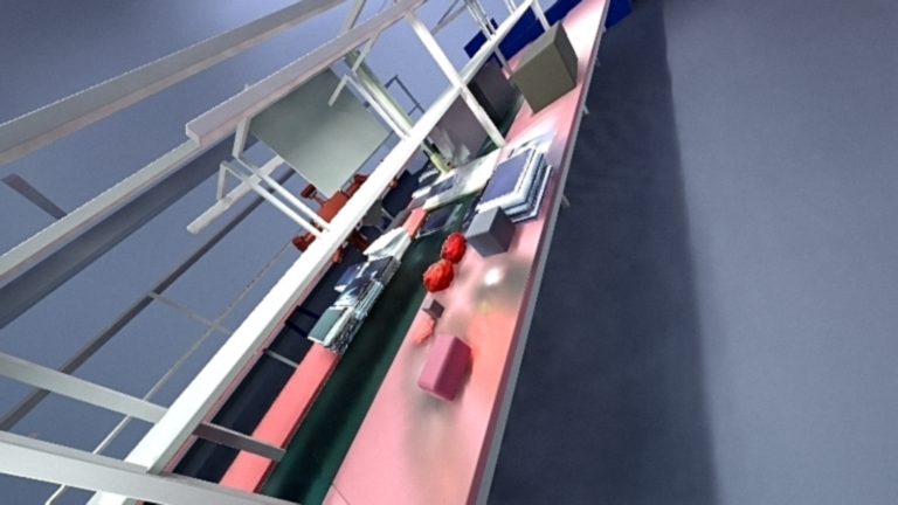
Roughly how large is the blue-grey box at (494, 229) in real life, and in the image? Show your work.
Actual span: about 17.8 cm
Edge pixels: (473, 248), (509, 217)
Apparent span = sqrt((509 - 473)^2 + (248 - 217)^2) = 48 px
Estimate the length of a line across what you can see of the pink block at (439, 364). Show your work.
Actual span: about 10.7 cm
Edge pixels: (426, 359), (463, 373)
Apparent span = sqrt((463 - 426)^2 + (373 - 359)^2) = 40 px
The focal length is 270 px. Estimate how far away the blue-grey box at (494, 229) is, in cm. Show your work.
Depth = focal length * actual span / apparent span = 270 * 17.8 / 48 = 100.1 cm
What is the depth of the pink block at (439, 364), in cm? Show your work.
Depth = focal length * actual span / apparent span = 270 * 10.7 / 40 = 72.2 cm
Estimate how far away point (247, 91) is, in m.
0.677
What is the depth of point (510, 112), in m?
2.214
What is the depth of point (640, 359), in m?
1.145
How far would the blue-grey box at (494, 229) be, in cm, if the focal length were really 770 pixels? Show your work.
Depth = focal length * actual span / apparent span = 770 * 17.8 / 48 = 285.5 cm
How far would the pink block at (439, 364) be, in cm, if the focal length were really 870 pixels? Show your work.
Depth = focal length * actual span / apparent span = 870 * 10.7 / 40 = 232.7 cm
